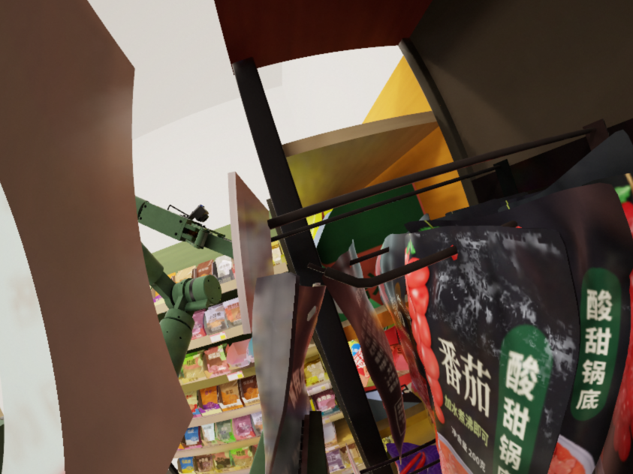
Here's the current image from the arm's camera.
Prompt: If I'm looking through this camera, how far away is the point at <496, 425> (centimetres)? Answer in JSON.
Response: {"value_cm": 8.3}

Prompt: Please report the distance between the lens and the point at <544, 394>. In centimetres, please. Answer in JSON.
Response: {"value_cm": 5.8}

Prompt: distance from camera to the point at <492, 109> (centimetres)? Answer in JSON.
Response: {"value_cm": 28.5}

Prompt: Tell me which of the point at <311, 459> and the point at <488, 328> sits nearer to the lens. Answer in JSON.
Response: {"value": "point at <311, 459>"}

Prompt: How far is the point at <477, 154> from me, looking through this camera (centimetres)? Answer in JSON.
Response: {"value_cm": 34.9}

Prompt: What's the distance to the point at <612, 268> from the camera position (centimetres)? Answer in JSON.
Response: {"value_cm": 7.1}

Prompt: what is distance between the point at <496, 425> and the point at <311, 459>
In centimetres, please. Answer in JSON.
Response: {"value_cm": 8.1}

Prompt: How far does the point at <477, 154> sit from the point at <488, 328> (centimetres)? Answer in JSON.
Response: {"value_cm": 34.3}

